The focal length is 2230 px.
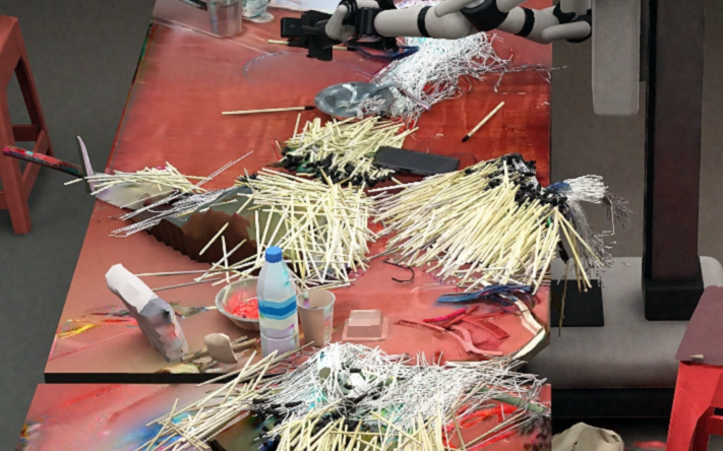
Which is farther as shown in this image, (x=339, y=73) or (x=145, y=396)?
(x=339, y=73)

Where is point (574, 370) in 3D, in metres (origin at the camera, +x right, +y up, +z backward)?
(0.459, -0.313, -4.814)

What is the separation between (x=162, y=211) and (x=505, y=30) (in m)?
0.93

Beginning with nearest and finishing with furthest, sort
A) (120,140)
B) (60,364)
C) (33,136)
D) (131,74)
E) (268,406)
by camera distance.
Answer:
(268,406)
(60,364)
(120,140)
(33,136)
(131,74)

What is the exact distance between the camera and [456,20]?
444.9cm

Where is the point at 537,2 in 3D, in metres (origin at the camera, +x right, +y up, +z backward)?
(0.421, 0.535, -5.345)

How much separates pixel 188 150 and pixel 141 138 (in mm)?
126

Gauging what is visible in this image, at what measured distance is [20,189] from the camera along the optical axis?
5.77m

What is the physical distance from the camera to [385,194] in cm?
452.0

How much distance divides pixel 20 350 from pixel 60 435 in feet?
5.00

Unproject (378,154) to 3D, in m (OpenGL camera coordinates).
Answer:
(0.036, 0.146, -4.620)

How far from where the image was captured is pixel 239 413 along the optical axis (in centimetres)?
375.3

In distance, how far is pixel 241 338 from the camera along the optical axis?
4.03 m

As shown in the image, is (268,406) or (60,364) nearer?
(268,406)

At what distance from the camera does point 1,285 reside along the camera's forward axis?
5.58 meters

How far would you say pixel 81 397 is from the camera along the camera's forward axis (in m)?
3.91

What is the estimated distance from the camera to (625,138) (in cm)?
613.3

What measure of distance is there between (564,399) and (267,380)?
44.57 inches

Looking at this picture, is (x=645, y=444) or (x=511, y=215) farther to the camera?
(x=645, y=444)

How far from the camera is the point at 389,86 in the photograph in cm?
486.4

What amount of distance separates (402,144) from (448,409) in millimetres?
1037

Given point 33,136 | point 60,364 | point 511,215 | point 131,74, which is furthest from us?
point 131,74

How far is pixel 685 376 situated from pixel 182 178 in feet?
3.53
